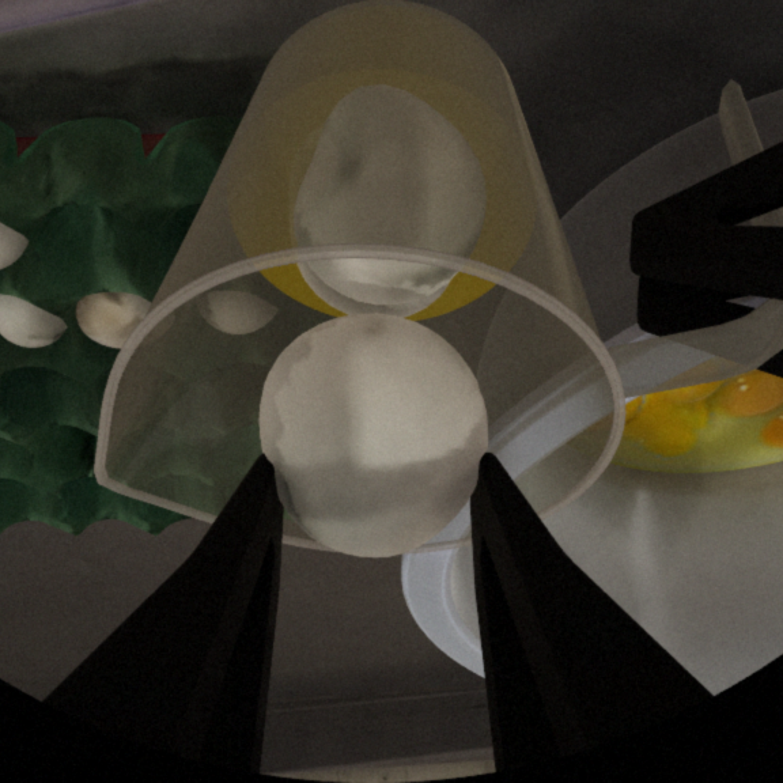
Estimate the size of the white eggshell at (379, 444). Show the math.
Physical span ≈ 4.3 cm
Edges: (335, 318), (416, 547)
Apparent span = sqrt((416 - 335)^2 + (547 - 318)^2) = 243 px
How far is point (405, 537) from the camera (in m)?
0.129
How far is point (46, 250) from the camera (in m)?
0.324
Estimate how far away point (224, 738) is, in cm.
11.8
